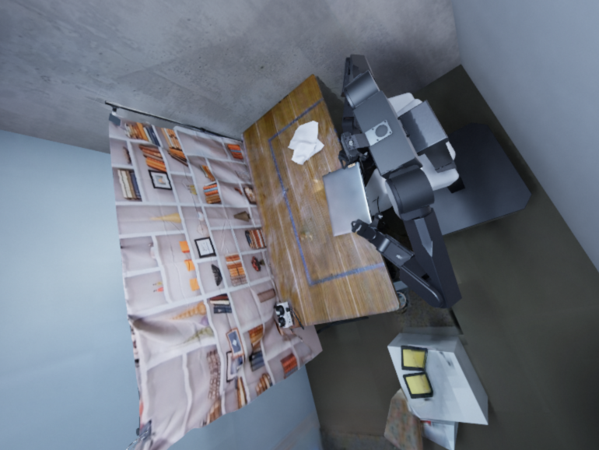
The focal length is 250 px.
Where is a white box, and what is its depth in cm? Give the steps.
Pixel: (446, 383)
Opposite edges: (406, 397), (472, 364)
Span in pixels = sqrt((472 - 406)**2 + (397 - 364)**2) = 74 px
Real span ~ 47.6 cm
Depth = focal length * real span / span in pixels = 250 * 47.6 / 74 = 160.8 cm
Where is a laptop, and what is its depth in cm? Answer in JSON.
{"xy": [341, 198], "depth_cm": 138.2}
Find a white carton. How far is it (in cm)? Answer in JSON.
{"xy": [442, 431], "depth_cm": 146.6}
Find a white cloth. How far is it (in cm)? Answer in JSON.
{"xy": [309, 146], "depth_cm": 153.1}
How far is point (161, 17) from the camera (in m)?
1.136
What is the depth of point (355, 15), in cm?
134.6
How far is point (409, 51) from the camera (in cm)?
166.5
